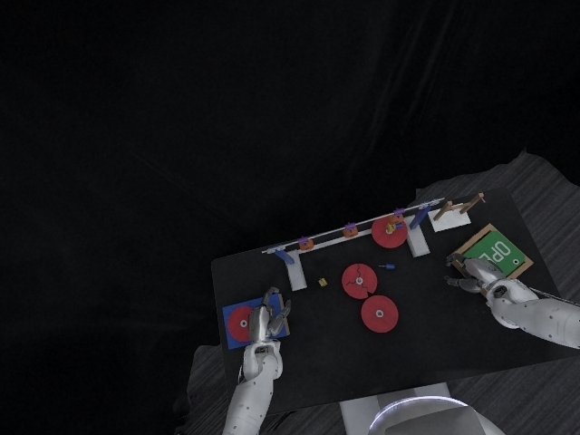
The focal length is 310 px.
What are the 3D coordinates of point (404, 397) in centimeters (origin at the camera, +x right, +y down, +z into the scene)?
(43.3, 67.9, 118.0)

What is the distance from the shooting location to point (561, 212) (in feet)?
5.844

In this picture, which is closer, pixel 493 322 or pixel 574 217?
pixel 493 322

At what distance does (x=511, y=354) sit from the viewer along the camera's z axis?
1.017m

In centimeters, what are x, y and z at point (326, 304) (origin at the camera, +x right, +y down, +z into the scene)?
(13.8, 32.4, 117.2)

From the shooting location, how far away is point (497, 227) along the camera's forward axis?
1131 mm

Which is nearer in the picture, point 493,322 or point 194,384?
point 493,322

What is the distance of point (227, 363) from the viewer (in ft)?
3.870

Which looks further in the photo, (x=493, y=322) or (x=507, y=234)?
(x=507, y=234)

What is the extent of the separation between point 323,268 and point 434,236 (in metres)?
0.430

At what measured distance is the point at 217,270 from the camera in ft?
4.235

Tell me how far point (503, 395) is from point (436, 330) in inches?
37.01

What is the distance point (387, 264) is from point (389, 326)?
22.1 cm

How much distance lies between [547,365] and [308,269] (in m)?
1.413

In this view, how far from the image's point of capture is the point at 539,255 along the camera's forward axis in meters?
1.082

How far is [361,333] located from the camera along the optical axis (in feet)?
3.676

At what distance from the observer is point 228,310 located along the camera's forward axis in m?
1.172
